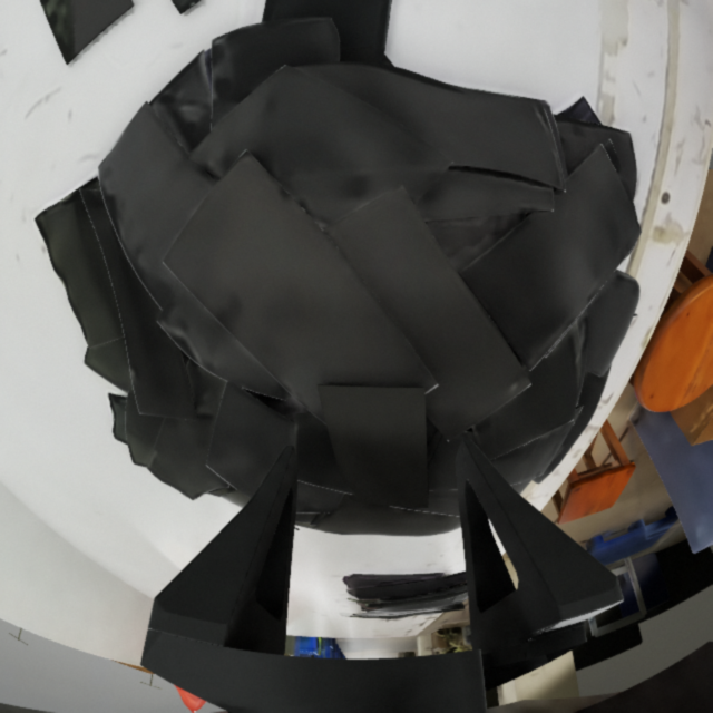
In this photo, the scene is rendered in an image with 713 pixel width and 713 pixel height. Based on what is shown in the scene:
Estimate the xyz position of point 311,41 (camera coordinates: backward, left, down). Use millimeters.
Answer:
(-98, 17, -119)

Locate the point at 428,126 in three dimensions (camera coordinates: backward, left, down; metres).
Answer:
(-0.111, -0.026, -0.084)

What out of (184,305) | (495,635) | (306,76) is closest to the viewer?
(495,635)

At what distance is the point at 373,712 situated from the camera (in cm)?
4.3

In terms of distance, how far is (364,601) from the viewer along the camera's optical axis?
56.4cm

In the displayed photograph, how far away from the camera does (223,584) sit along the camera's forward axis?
65 mm

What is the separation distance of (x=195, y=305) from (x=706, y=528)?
5.535 ft

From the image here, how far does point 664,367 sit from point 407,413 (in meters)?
0.56

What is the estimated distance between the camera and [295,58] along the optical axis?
101 millimetres

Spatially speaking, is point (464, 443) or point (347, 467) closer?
point (464, 443)

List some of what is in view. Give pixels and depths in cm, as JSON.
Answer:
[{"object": "flat black strip", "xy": [381, 457], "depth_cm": 16.2}]

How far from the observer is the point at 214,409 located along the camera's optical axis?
199 millimetres

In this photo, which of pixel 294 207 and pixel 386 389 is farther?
pixel 386 389

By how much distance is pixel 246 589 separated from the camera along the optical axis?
0.222 feet

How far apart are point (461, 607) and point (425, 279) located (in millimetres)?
694

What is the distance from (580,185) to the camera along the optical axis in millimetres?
121

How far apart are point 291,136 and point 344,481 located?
16.2 centimetres

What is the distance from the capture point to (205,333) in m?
0.16
